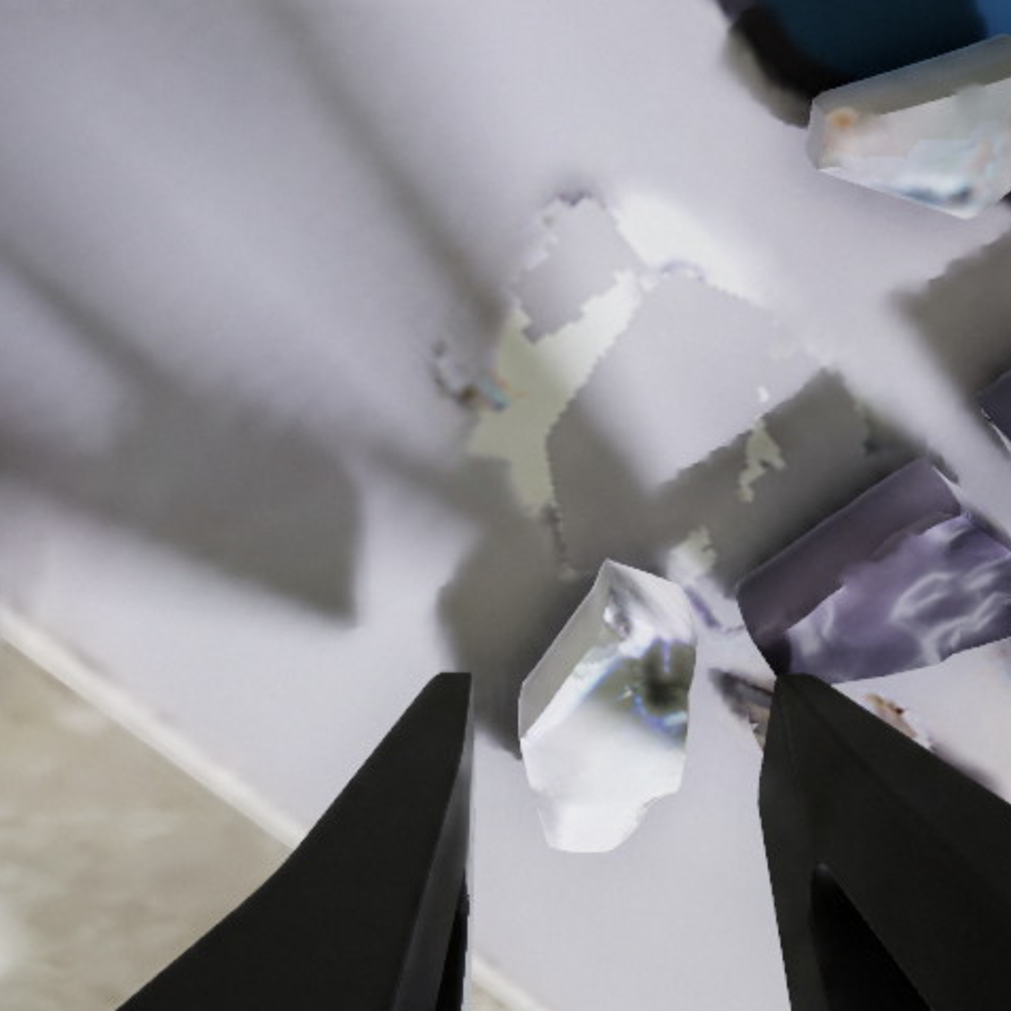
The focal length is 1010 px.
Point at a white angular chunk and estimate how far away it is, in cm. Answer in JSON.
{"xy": [616, 665], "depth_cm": 8.2}
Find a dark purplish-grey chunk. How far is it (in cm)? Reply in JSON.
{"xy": [828, 601], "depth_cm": 8.0}
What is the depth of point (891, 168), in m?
0.07
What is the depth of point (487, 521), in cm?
8.7
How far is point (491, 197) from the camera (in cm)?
7.4
